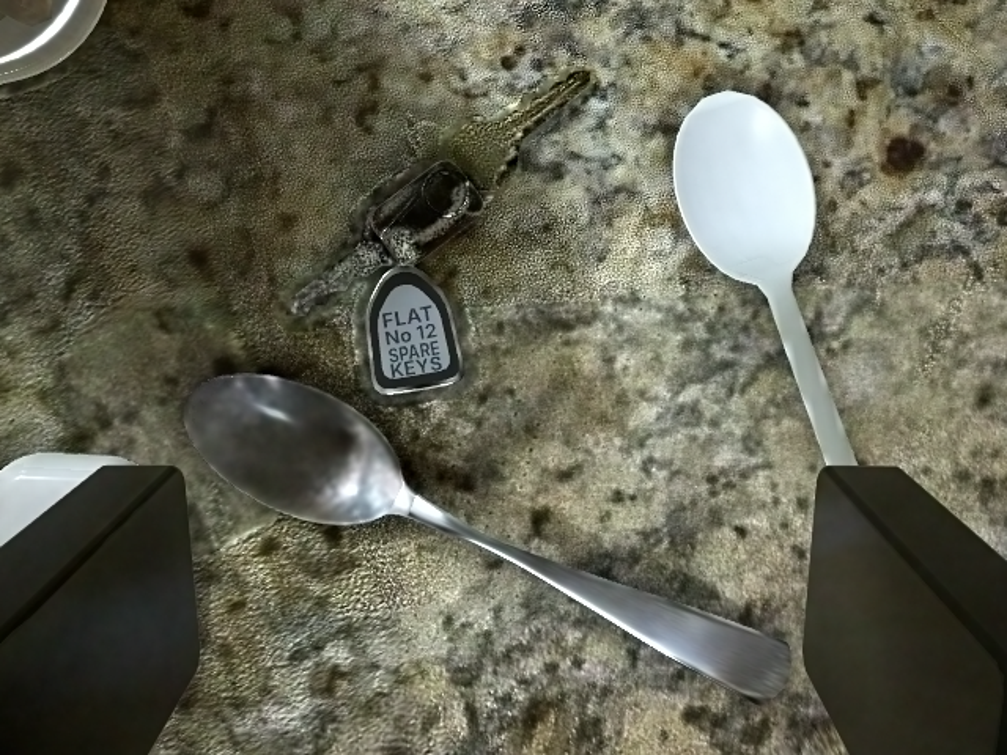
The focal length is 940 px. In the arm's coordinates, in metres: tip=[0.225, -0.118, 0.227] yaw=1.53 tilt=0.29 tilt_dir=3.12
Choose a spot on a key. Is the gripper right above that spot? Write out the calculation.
Key: pixel (405, 359)
Where the gripper would land: (505, 476)
Offset right in the image ≈ -0.027 m
Offset up in the image ≈ 0.032 m
Image right, in the arm's axes = (cos(yaw), sin(yaw)) = (cos(1.53), sin(1.53)) = (0.041, 0.999)
Image up, in the arm's axes = (-sin(yaw), cos(yaw)) = (-0.999, 0.041)
Move = offset right × image right + offset up × image up = -0.027 × (0.041, 0.999) + 0.032 × (-0.999, 0.041) = (-0.033, -0.026) m
Goal = tip + move = (0.225, -0.118) + (-0.033, -0.026) = (0.192, -0.144) m
Distance to move = √((-0.033)² + (-0.026)²) = 0.042 m
Lined up (within 0.02 m)? 0.042 ≥ 0.02, so no
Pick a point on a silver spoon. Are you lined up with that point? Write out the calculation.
Silver spoon: pixel (334, 471)
Where the gripper would land: (505, 476)
Offset right in the image ≈ -0.046 m
Offset up in the image ≈ 0.001 m
Image right, in the arm's axes = (cos(yaw), sin(yaw)) = (cos(1.53), sin(1.53)) = (0.041, 0.999)
Image up, in the arm's axes = (-sin(yaw), cos(yaw)) = (-0.999, 0.041)
Move = offset right × image right + offset up × image up = -0.046 × (0.041, 0.999) + 0.001 × (-0.999, 0.041) = (-0.003, -0.046) m
Goal = tip + move = (0.225, -0.118) + (-0.003, -0.046) = (0.222, -0.164) m
Distance to move = √((-0.003)² + (-0.046)²) = 0.046 m
Lined up (within 0.02 m)? 0.046 ≥ 0.02, so no
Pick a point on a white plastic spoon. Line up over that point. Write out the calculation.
White plastic spoon: pixel (751, 202)
Where the gripper would land: (505, 476)
Offset right in the image ≈ 0.069 m
Offset up in the image ≈ 0.075 m
Image right, in the arm's axes = (cos(yaw), sin(yaw)) = (cos(1.53), sin(1.53)) = (0.041, 0.999)
Image up, in the arm's axes = (-sin(yaw), cos(yaw)) = (-0.999, 0.041)
Move = offset right × image right + offset up × image up = 0.069 × (0.041, 0.999) + 0.075 × (-0.999, 0.041) = (-0.072, 0.072) m
Goal = tip + move = (0.225, -0.118) + (-0.072, 0.072) = (0.153, -0.046) m
Distance to move = √((-0.072)² + 0.072²) = 0.102 m
Lined up to begin with (within 0.02 m)? 0.102 ≥ 0.02, so no
